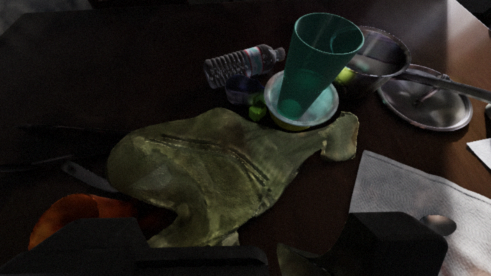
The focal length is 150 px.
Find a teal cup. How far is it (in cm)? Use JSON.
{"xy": [328, 44], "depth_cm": 23.2}
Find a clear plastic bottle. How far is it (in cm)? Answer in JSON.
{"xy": [216, 68], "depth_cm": 31.8}
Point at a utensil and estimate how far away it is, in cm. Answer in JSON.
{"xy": [77, 172], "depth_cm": 28.8}
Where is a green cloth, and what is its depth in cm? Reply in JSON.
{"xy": [186, 157], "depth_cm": 24.8}
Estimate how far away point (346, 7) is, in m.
0.511
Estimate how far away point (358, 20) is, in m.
0.478
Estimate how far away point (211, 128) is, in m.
0.272
